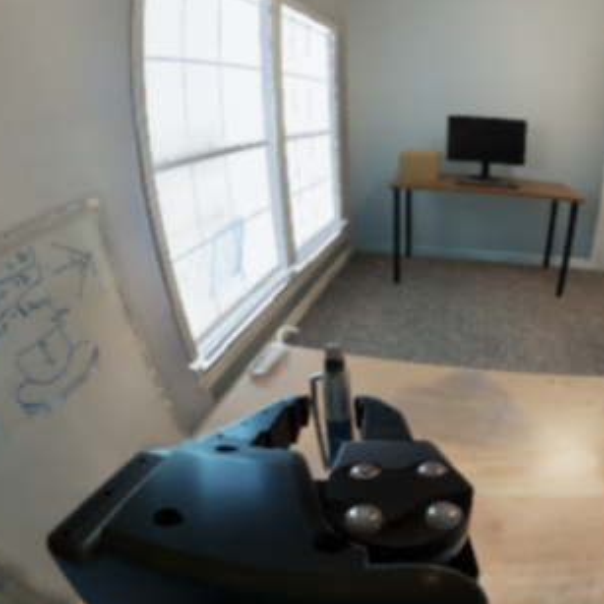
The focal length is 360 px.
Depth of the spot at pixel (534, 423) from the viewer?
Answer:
0.30 m
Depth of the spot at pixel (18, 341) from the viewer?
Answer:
0.69 m
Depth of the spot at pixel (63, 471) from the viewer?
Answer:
0.78 m
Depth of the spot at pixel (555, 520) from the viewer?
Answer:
0.20 m
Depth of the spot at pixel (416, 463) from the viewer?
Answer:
0.05 m
